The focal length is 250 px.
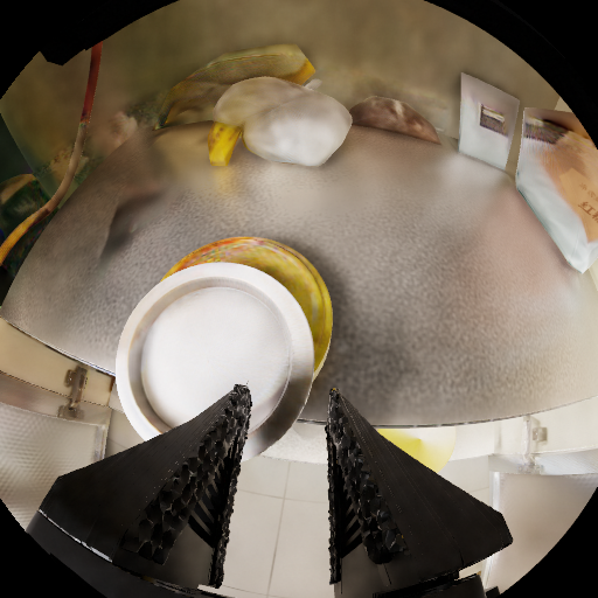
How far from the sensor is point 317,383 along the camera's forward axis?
135mm

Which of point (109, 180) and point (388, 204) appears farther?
point (109, 180)

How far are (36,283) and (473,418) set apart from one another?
0.440 metres

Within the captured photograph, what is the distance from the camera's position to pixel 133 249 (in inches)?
7.42

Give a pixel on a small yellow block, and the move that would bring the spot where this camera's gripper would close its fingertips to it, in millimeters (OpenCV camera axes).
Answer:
(221, 155), offset (-85, -205, 149)

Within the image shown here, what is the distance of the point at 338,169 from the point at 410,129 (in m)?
0.179

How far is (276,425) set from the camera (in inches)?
3.71

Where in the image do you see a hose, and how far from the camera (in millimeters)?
(70, 169), 239 millimeters

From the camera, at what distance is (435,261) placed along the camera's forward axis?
17.8 centimetres

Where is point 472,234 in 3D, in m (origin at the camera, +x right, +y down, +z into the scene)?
(0.170, -0.064, 0.195)

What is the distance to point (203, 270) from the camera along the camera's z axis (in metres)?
0.133

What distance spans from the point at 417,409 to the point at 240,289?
126 mm

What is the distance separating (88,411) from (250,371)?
0.475m

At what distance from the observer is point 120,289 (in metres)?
0.168

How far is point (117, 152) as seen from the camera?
0.317m

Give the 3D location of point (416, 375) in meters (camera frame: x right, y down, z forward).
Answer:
(0.072, 0.047, 0.135)

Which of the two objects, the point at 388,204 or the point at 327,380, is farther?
the point at 388,204

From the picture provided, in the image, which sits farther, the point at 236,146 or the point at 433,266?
the point at 236,146

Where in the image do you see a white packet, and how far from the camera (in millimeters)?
(478, 112), 236 millimeters

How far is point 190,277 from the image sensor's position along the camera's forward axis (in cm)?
13.1
